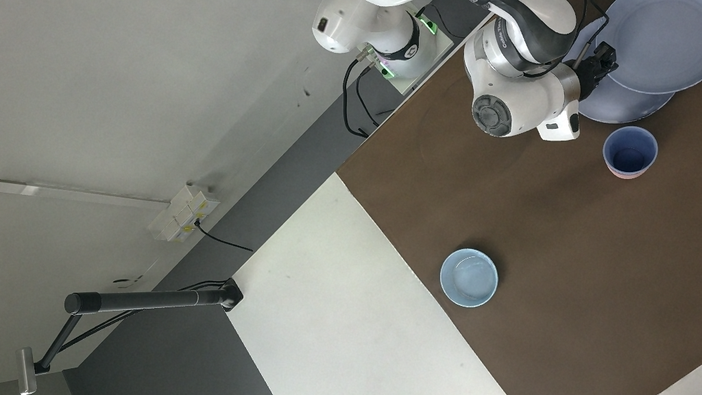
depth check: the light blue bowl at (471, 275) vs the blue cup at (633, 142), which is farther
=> light blue bowl
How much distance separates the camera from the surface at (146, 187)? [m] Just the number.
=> 1.936
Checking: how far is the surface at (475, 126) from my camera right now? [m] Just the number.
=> 1.182
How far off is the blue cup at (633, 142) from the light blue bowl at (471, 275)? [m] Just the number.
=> 0.409
